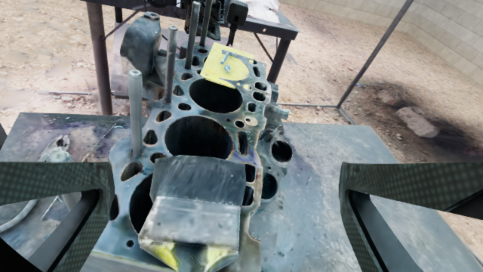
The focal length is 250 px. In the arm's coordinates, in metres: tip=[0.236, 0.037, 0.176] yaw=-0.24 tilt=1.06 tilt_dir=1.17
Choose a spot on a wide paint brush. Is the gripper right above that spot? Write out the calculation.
Wide paint brush: at (195, 221)
Spot straight below the gripper: (187, 270)
Gap right in the picture ≈ 0.001 m
Gap up in the picture ≈ 0.034 m
Picture right, in the arm's axes = (cos(yaw), sin(yaw)) = (cos(-0.24), sin(-0.24)) = (0.971, -0.238)
Picture up, in the arm's axes = (-sin(yaw), cos(yaw)) = (0.238, 0.971)
Move = gap right × picture right + gap up × picture up = 0.001 × (0.971, -0.238) + 0.034 × (0.238, 0.971) = (0.009, 0.033) m
New position = tip + move = (0.236, 0.037) + (0.009, 0.033) = (0.245, 0.070) m
Length of the move = √(0.009² + 0.033²) = 0.034 m
Lined up (within 0.02 m)? 0.034 ≥ 0.02, so no
